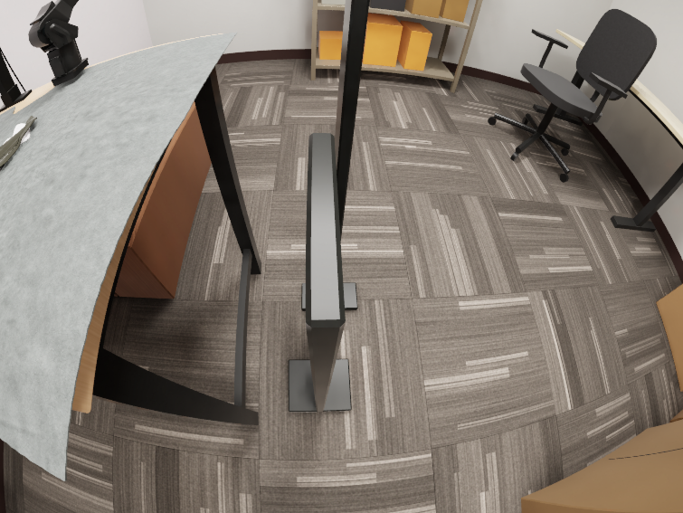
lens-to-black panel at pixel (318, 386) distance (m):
0.331
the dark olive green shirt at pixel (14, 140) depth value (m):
0.240
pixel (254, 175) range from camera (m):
1.285
